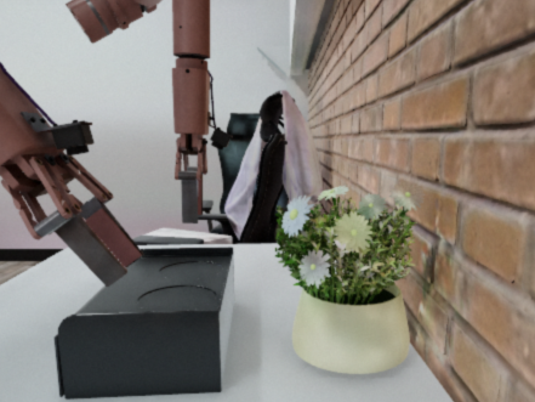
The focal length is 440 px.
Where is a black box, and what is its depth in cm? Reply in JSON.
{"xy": [185, 292], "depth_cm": 49.1}
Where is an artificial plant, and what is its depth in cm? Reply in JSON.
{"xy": [357, 337], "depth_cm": 43.4}
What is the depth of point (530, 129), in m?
0.311
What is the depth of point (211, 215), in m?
2.131
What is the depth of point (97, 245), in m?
0.357
